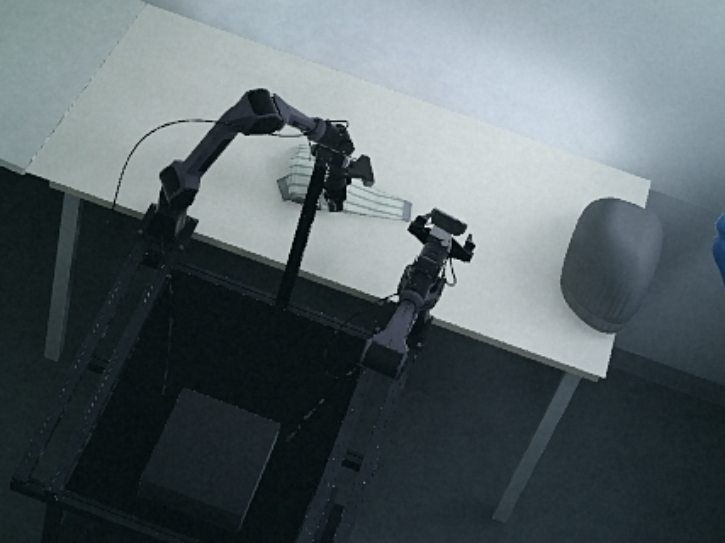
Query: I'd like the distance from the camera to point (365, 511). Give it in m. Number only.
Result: 4.76
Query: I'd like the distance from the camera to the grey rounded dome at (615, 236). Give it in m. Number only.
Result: 4.18
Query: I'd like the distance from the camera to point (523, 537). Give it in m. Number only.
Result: 4.82
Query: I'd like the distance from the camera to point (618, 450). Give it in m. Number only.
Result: 5.07
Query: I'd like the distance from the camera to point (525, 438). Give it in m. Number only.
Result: 5.03
